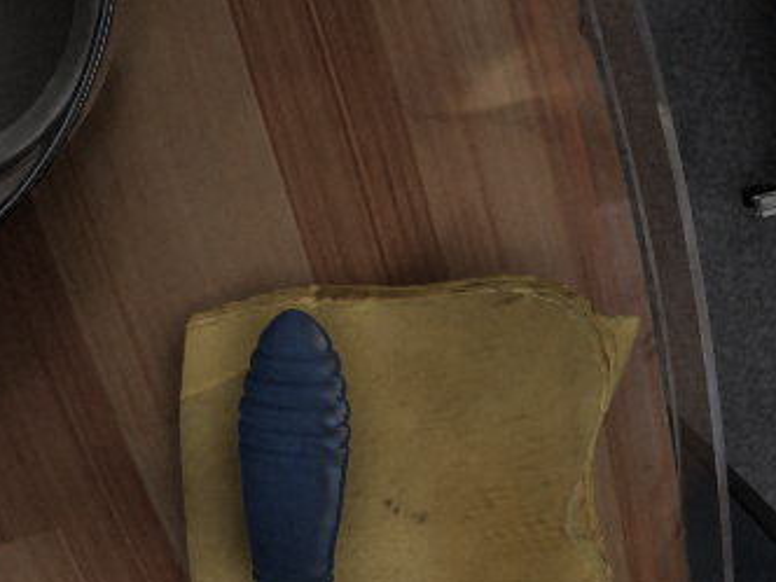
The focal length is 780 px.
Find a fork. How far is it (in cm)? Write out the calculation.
Position in the image: (291, 566)
Opposite edges: (243, 497), (343, 497)
Span in pixels = 343 - 243 = 100 px
Physical span: about 2.3 cm
Distance = focal length * physical span / span in pixels = 780 * 2.3 / 100 = 17.9 cm
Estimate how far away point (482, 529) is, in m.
0.185
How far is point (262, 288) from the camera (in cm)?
18.4
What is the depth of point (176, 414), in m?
0.195
